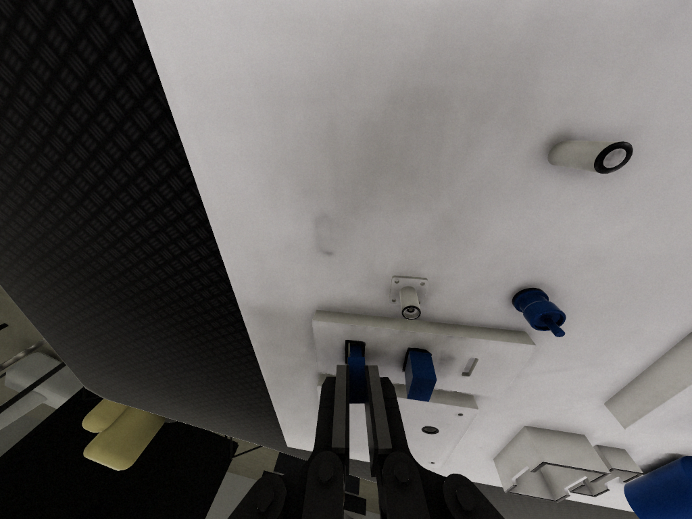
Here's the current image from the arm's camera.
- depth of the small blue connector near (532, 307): 9.1 cm.
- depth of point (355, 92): 7.1 cm.
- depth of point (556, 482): 16.6 cm.
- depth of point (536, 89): 6.4 cm.
